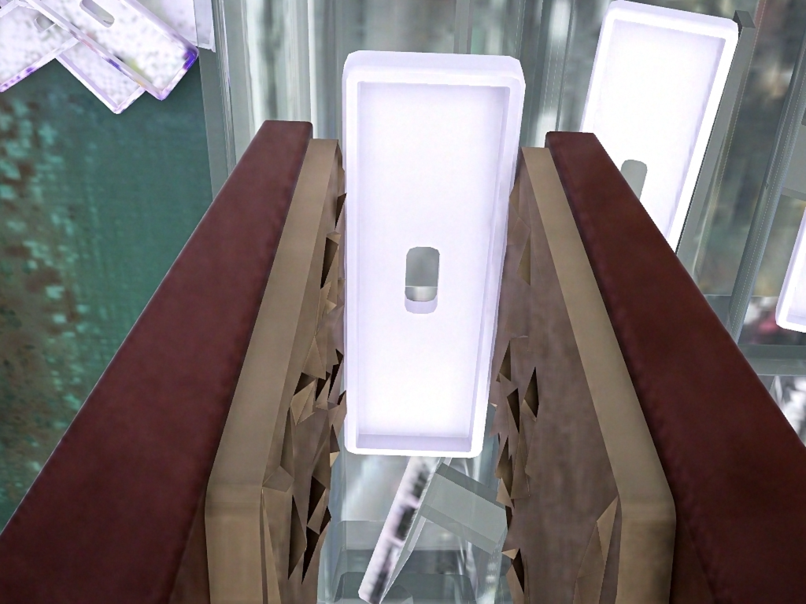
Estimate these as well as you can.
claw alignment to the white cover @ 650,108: right 22 millimetres; up 6 millimetres
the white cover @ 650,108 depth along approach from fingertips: 24 millimetres
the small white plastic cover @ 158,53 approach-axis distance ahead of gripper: 107 millimetres
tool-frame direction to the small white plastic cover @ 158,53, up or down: down
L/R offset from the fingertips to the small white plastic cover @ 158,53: left 47 millimetres
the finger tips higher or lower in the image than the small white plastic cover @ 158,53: lower
